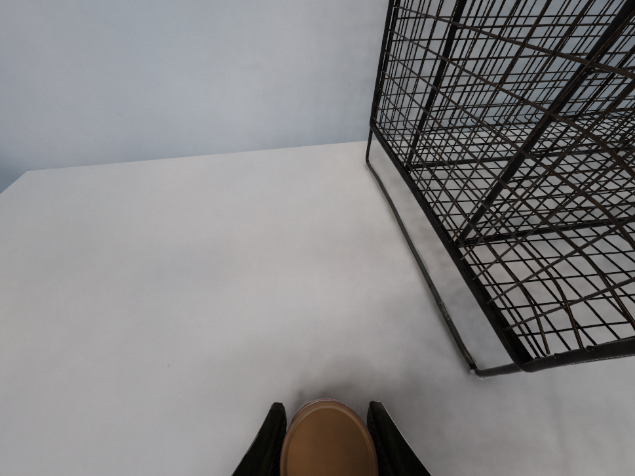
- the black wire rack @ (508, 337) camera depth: 9.5 centimetres
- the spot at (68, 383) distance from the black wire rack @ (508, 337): 23.3 centimetres
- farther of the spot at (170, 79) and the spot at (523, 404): the spot at (170, 79)
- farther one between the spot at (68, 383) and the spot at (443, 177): the spot at (443, 177)
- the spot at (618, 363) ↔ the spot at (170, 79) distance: 40.7 centimetres
